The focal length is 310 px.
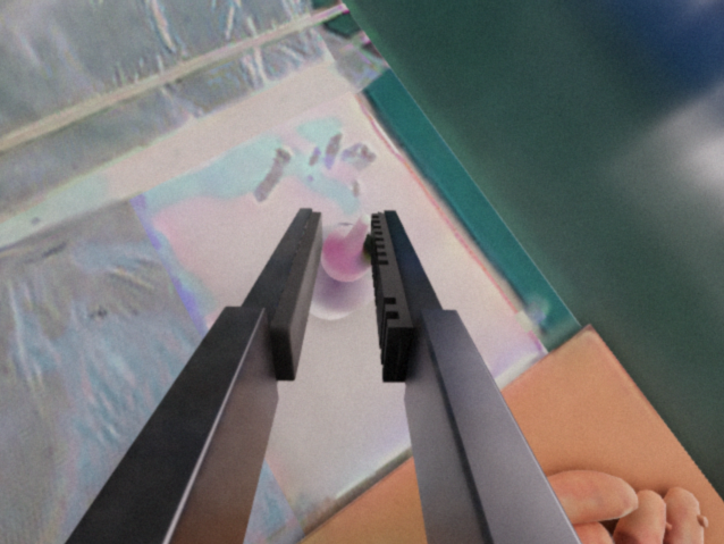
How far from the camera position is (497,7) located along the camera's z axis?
0.269m

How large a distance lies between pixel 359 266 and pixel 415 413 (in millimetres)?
52

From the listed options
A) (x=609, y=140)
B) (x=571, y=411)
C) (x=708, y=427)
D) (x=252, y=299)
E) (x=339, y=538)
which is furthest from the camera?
(x=609, y=140)

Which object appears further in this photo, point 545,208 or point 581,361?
point 545,208

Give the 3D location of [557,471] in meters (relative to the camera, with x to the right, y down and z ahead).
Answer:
(0.105, 0.107, 0.168)

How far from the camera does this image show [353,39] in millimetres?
233

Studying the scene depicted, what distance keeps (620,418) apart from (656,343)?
0.226ft

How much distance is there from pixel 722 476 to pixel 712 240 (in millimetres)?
156

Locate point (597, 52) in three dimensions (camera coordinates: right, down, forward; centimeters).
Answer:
(19.7, -18.3, 26.3)

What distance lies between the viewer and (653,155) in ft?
0.796

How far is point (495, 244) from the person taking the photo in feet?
0.661

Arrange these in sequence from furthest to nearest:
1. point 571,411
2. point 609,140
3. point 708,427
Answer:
point 609,140, point 708,427, point 571,411

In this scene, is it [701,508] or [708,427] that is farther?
[708,427]

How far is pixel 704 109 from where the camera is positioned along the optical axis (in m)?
0.256

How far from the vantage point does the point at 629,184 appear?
23.5 centimetres

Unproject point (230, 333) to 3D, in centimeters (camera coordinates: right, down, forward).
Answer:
(-1.6, 0.8, 3.9)

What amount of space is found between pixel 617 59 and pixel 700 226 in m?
0.151

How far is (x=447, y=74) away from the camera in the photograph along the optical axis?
24.9 centimetres

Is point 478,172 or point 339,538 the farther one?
point 478,172

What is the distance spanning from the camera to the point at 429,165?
212 millimetres

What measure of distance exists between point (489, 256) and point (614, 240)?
103 millimetres

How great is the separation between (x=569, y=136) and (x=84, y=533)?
0.309 metres

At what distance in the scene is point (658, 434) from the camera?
176 mm
